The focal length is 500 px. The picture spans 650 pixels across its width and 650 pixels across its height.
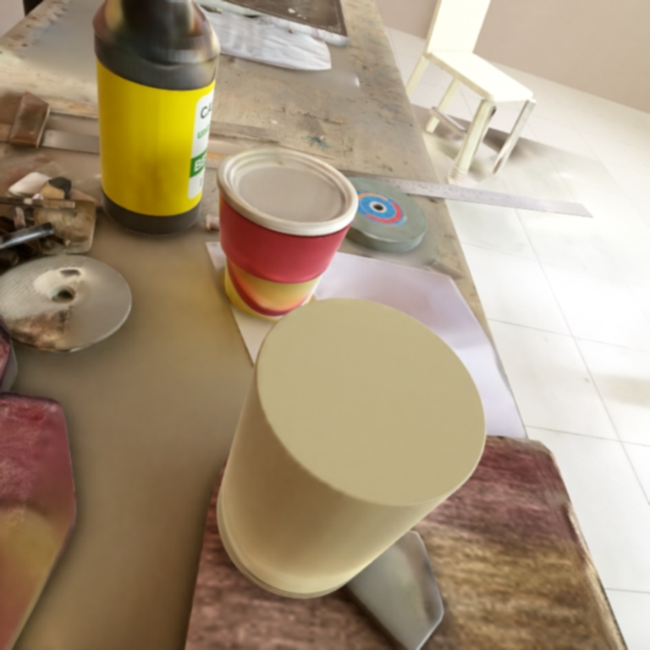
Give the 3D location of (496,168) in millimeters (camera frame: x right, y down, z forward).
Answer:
(866, -789, 2549)

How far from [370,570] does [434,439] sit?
142mm

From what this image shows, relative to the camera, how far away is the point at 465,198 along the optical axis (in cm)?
72.3

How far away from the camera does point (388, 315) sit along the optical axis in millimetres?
242

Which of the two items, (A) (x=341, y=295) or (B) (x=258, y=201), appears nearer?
(B) (x=258, y=201)

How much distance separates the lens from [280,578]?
252mm

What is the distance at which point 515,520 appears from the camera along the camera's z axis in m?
0.36

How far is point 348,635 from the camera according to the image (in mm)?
284

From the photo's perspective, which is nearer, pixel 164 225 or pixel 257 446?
pixel 257 446

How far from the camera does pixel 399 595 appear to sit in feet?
0.97

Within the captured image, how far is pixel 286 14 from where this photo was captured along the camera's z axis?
100.8cm

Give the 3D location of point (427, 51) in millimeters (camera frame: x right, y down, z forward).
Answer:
(461, -1227, 2259)

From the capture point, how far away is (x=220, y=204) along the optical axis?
1.251ft

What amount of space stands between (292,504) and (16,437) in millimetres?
209

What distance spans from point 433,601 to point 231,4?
41.36 inches

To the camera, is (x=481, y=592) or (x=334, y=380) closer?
(x=334, y=380)

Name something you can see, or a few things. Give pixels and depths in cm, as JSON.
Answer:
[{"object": "grey disc", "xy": [46, 300], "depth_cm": 36.6}, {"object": "red yellow tub", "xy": [267, 257], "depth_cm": 37.7}, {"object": "white chair", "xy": [454, 50], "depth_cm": 236.3}, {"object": "cream cylindrical container", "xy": [303, 509], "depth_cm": 19.4}, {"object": "white sheet", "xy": [256, 46], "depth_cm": 89.7}]

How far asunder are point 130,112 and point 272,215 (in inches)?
5.95
